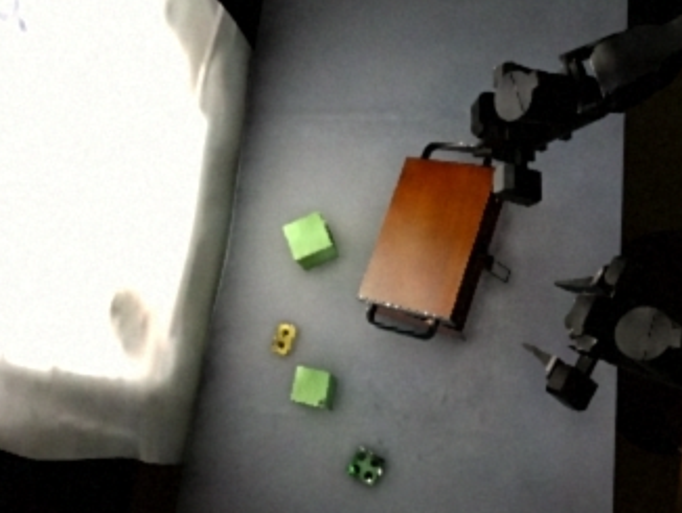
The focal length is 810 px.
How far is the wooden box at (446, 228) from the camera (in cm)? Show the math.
True size ≈ 25.5 cm
Opposite edges: (409, 337), (469, 163)
Apparent size = √((469 - 409)² + (337 - 163)²) = 184 px
Depth = focal length × true size / apparent size = 810 × 25.5 / 184 = 112.3 cm
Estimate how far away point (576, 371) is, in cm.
94.0
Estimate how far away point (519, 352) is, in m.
1.130
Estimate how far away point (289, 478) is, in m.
1.185
